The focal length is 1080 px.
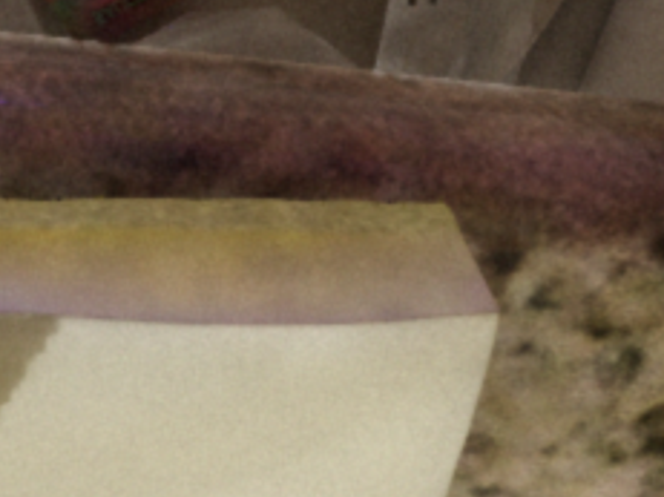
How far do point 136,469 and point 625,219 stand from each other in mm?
97

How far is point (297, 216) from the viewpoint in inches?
4.61

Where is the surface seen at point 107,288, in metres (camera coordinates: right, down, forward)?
(-0.021, 0.004, 0.102)

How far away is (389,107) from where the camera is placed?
0.567 feet

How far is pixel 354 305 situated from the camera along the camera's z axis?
0.344ft

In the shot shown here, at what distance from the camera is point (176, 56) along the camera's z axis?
0.566ft

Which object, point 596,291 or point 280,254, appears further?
point 596,291

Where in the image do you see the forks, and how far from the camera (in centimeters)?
(467, 24), 28.6 centimeters

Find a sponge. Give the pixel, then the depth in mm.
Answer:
[260, 458], 112 mm

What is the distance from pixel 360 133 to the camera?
0.167m

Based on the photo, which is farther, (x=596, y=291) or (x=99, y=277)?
(x=596, y=291)

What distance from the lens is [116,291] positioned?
0.101 m

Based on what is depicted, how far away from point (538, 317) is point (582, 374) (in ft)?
0.053

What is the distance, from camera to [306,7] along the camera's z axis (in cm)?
28.2

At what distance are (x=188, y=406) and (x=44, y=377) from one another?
0.048 ft

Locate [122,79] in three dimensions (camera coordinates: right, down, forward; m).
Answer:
(-0.032, -0.026, 0.161)

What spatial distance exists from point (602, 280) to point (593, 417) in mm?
31

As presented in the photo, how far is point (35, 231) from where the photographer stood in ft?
0.354
